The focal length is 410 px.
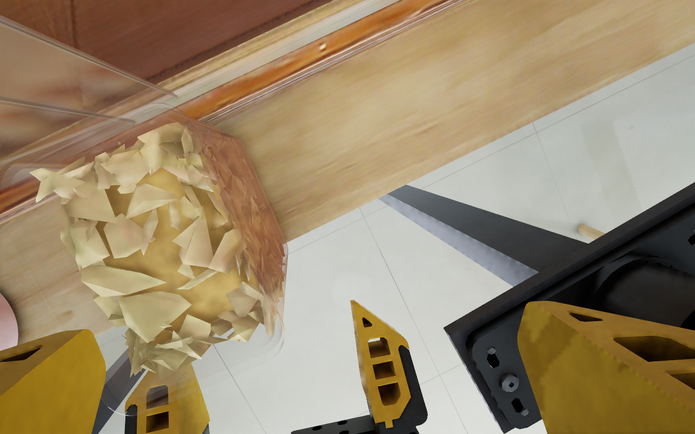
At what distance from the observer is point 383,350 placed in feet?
0.75

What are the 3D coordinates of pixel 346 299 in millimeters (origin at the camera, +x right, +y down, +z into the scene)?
(-4, 262, 1313)

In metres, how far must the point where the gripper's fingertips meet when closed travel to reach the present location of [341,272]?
1.21

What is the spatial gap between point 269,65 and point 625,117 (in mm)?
1449

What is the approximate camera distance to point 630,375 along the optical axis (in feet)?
0.21

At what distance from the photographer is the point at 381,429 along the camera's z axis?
0.20 metres

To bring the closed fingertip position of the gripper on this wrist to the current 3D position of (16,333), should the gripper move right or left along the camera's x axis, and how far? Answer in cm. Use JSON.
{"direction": "left", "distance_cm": 18.7}

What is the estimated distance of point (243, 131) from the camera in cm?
24.1

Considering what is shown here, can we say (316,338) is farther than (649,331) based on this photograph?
Yes

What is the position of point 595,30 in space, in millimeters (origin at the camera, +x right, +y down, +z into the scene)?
(151, -114, 252)

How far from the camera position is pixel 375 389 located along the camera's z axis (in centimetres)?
20.9

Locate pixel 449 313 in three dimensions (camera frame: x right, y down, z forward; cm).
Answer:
(33.4, 31.8, 135.4)

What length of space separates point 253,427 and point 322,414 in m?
0.23

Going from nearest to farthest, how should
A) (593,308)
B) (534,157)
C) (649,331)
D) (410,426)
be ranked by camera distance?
1. (649,331)
2. (410,426)
3. (593,308)
4. (534,157)

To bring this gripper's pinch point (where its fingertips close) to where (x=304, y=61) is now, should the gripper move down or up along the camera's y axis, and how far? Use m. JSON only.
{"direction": "up", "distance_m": 0.107}

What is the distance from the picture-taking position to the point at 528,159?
1.30 metres

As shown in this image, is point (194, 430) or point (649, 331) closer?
point (649, 331)

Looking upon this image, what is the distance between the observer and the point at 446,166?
4.188 feet

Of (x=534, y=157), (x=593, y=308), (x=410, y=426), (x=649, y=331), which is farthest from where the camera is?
(x=534, y=157)

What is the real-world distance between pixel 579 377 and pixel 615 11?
26.2 centimetres

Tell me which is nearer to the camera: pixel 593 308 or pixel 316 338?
pixel 593 308

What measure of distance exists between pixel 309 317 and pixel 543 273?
111.3 centimetres

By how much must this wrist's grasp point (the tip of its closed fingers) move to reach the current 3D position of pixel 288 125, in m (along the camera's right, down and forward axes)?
(-0.029, -0.080, 0.149)

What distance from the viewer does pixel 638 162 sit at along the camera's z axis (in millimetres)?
1335

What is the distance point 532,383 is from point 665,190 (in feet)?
5.31

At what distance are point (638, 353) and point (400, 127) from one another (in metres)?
0.19

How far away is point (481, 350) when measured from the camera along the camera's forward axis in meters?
0.25
